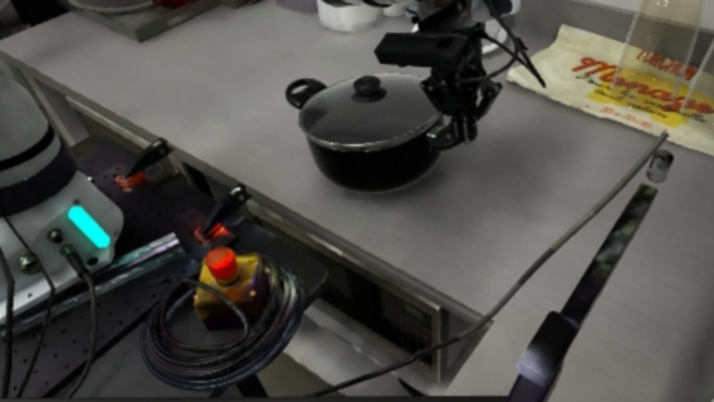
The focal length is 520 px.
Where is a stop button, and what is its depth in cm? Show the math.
Position in the image: (243, 274)
Endpoints: (225, 296), (260, 257)
Size in pixels = √((260 - 225)² + (296 - 257)²) = 52 px
True size ≈ 6.7 cm
Depth = focal length · true size / size in pixels = 520 · 6.7 / 52 = 67.0 cm
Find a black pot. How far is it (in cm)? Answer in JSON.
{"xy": [371, 173], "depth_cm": 82.2}
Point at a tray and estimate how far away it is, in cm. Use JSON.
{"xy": [203, 2], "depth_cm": 139.4}
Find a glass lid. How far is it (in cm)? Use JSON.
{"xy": [330, 119], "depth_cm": 82.1}
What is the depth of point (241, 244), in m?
0.775
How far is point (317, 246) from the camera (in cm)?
102.7
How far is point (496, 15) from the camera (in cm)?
61.2
